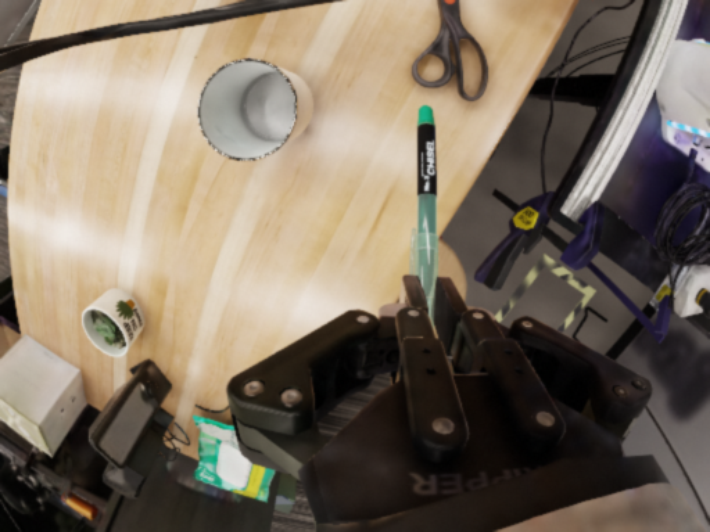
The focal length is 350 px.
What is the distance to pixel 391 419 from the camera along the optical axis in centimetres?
7.7

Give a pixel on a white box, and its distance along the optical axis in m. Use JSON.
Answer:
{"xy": [45, 387], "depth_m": 0.416}

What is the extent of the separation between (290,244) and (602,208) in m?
0.36

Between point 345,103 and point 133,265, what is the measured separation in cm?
32.5

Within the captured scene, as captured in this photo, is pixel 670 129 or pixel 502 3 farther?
pixel 670 129

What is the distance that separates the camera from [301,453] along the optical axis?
7.2 cm

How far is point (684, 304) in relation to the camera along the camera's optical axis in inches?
15.80

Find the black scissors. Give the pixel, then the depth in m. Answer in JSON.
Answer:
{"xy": [447, 13], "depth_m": 0.245}

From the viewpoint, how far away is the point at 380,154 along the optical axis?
0.32 meters

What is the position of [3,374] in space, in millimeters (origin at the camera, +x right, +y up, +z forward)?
(-630, -195, 373)

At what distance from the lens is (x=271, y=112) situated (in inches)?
11.77

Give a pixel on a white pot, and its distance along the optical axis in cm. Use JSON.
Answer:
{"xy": [100, 322], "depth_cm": 36.8}

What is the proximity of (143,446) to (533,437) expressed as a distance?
586mm

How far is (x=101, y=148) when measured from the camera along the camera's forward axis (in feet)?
1.04

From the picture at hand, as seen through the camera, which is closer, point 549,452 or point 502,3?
point 549,452

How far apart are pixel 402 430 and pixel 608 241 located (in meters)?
0.50

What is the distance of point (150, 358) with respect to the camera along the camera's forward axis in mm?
458

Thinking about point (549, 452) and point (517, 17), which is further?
point (517, 17)

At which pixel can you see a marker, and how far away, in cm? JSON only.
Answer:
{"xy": [427, 144], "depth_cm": 17.6}

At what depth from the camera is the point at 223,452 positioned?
1.692ft

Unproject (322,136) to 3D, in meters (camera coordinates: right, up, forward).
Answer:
(-0.031, 0.124, 0.316)
